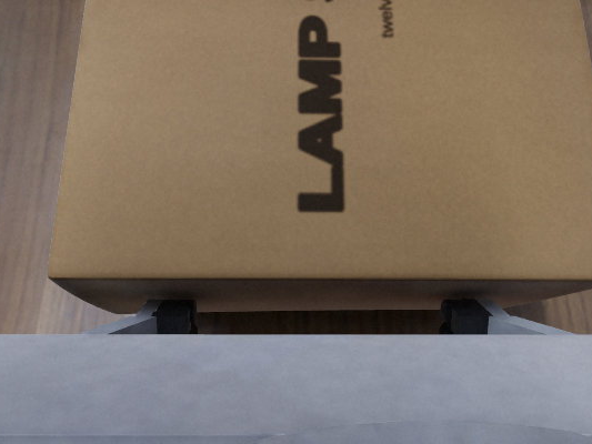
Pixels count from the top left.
In the real scene, the point at <301, 209> and the point at <97, 294> are separated by 0.07 metres, point to point.
The point at <97, 294> sits 0.15 metres from the camera.
Relative to the camera, the point at <61, 181> sits at a depth of 0.13 metres.
Between the point at <269, 90> and the point at <137, 309>, the one more in the foreground is the point at <269, 90>.
